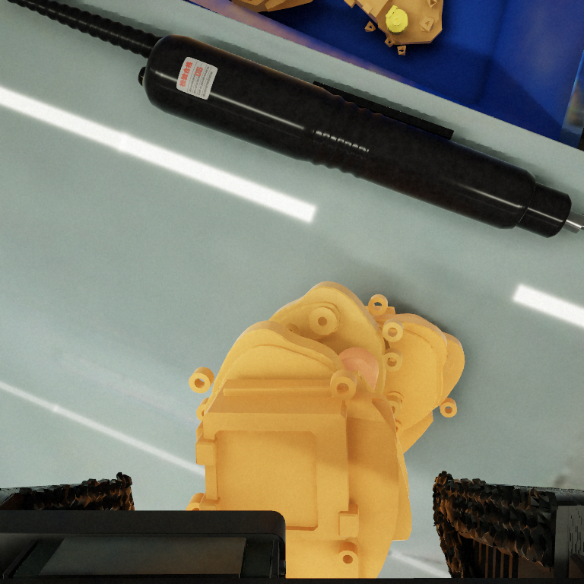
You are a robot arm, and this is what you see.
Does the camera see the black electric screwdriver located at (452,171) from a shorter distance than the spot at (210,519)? no
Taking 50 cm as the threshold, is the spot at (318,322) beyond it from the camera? no
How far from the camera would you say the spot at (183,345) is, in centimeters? The camera is 35.5 cm from the spot at (183,345).
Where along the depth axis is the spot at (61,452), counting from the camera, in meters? 0.389 m from the camera.
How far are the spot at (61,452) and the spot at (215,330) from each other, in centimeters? I get 13.8 cm.
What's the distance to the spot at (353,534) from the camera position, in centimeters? Looks like 19.7 cm.
